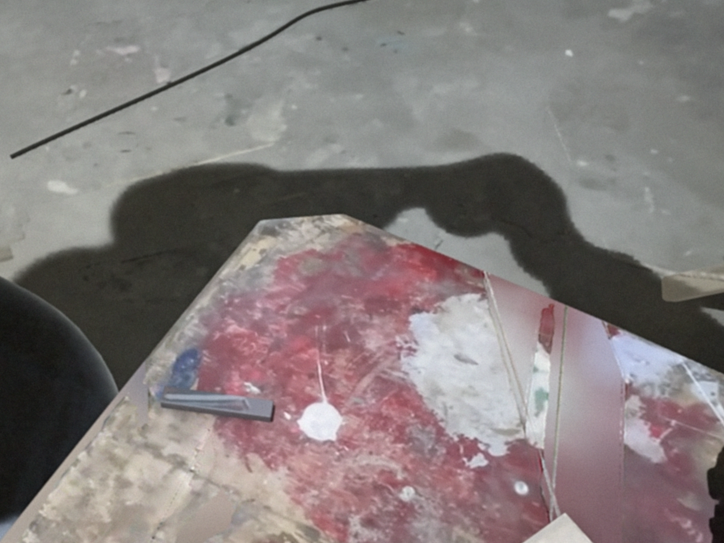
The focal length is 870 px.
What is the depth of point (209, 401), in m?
0.480
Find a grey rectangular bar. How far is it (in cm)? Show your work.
Location: (240, 411)
Endpoints: (161, 396), (272, 411)
Apparent size = √((272 − 161)² + (411 − 396)²) = 112 px
Real size ≈ 6.2 cm
Depth = focal length × real size / apparent size = 870 × 6.2 / 112 = 48.2 cm
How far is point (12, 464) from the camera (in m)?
0.666
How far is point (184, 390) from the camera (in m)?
0.484
